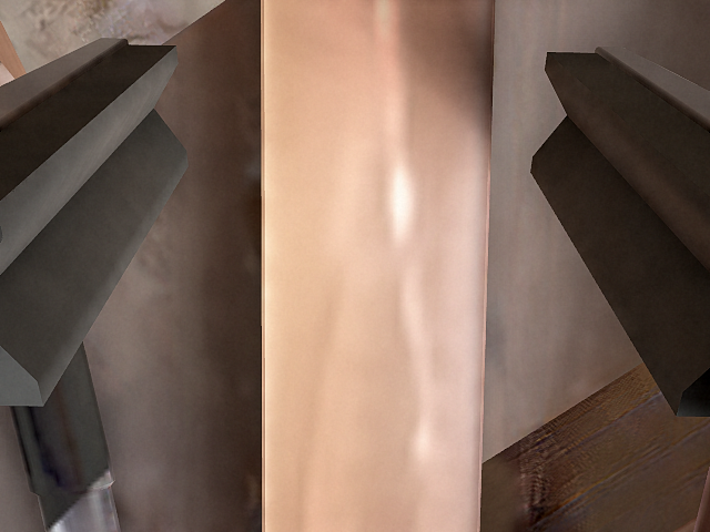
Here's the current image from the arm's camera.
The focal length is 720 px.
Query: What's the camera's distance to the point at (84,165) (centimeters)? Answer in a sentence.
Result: It's roughly 7.6 cm from the lens.
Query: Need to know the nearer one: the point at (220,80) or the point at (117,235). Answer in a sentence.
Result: It's the point at (117,235).
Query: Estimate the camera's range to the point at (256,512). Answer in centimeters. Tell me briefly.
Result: About 14.9 cm from the camera.
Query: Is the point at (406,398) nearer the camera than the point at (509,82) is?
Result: yes
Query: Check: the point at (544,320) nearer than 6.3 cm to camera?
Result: no
